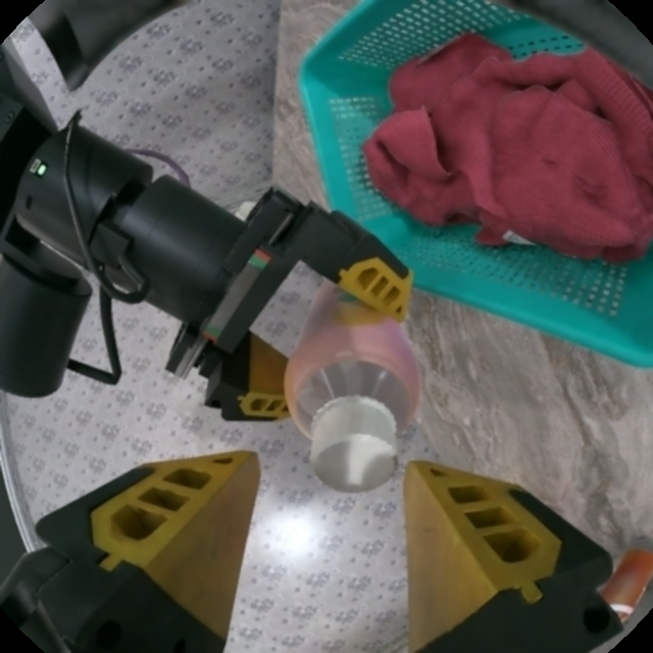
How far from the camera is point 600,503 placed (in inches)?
8.54

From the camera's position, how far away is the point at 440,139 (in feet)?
0.732

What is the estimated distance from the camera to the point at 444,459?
1.827 feet

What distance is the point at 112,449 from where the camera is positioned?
0.488 m

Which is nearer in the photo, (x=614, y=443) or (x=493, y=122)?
(x=493, y=122)

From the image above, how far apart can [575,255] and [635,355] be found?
0.097 metres

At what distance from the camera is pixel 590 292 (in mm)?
147

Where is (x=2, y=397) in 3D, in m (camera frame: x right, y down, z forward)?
(-0.884, 0.193, 0.442)

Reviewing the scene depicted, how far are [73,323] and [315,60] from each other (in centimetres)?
32.0

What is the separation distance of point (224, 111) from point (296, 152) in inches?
9.01

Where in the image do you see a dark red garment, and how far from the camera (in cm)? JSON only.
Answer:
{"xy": [594, 223], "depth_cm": 11.5}

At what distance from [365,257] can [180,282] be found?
0.075 metres

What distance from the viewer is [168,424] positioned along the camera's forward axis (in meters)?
0.538

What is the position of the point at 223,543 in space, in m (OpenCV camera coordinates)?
(-0.026, 0.055, 0.058)

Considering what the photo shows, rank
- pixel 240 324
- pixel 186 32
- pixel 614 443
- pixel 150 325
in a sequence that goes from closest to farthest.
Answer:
pixel 240 324 < pixel 614 443 < pixel 186 32 < pixel 150 325

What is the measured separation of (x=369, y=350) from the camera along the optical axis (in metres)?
0.115

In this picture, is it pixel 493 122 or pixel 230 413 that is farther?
pixel 493 122

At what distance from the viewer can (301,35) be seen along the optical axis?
342 millimetres
